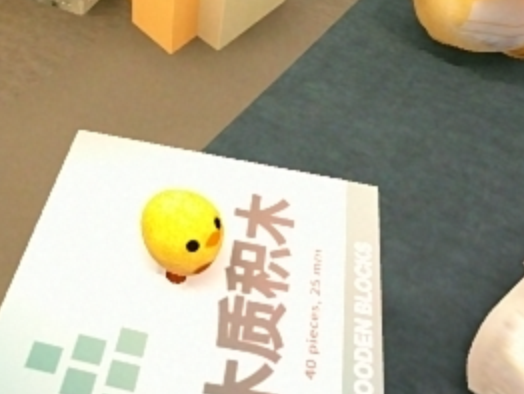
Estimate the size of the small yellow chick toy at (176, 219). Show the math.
True size ~ 3.8 cm
Edges: (161, 192), (204, 269)
Apparent size = sqrt((204 - 161)**2 + (269 - 192)**2) = 88 px
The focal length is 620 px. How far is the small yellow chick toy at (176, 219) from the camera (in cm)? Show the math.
Distance = focal length * true size / apparent size = 620 * 3.8 / 88 = 26.8 cm
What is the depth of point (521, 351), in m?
0.353
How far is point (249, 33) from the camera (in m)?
1.832
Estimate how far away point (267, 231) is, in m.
0.300
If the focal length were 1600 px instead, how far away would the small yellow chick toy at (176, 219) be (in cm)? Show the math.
Distance = focal length * true size / apparent size = 1600 * 3.8 / 88 = 69.1 cm
